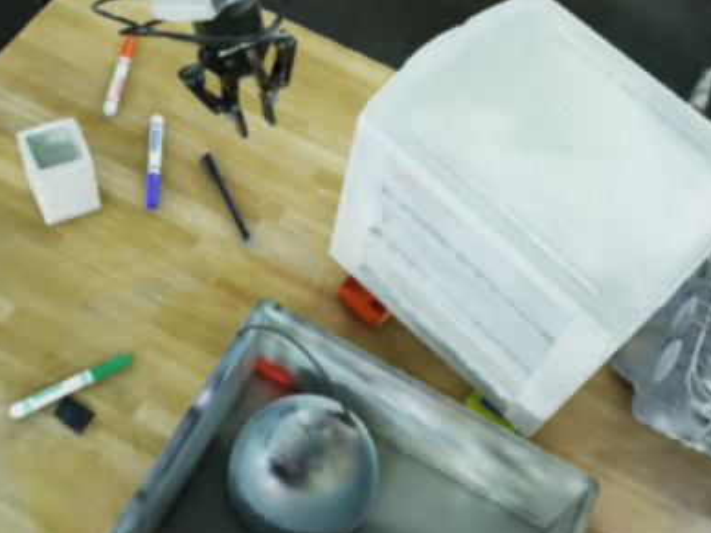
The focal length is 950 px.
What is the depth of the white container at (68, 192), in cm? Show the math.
True size ~ 11.5 cm
Edge pixels: (46, 123), (73, 216)
Size in pixels = sqrt((73 - 46)**2 + (216 - 123)**2) = 97 px
Distance from the camera = focal length * true size / size in pixels = 950 * 11.5 / 97 = 112.6 cm
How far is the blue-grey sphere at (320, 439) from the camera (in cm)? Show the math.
True size ~ 13.7 cm
Edge pixels: (239, 434), (372, 443)
Size in pixels = sqrt((372 - 239)**2 + (443 - 434)**2) = 133 px
Distance from the camera = focal length * true size / size in pixels = 950 * 13.7 / 133 = 97.9 cm
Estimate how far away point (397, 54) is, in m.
2.362
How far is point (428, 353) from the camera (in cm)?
111.2
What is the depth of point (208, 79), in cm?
127.0
